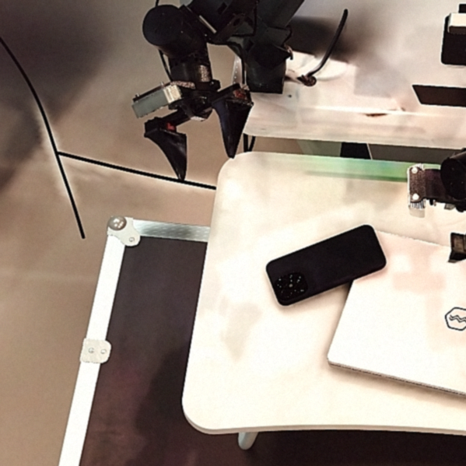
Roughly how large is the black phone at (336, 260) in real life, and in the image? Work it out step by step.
True span ≈ 16.4 cm
Edge pixels: (271, 286), (379, 244)
Span in pixels = √((379 - 271)² + (286 - 244)²) = 116 px
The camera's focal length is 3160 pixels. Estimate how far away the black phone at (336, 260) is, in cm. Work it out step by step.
Depth = focal length × true span / span in pixels = 3160 × 16.4 / 116 = 446.8 cm
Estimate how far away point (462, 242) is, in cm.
434.5
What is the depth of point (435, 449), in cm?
456.6
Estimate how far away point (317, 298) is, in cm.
449.1
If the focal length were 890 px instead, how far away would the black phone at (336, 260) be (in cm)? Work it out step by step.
Depth = focal length × true span / span in pixels = 890 × 16.4 / 116 = 125.8 cm
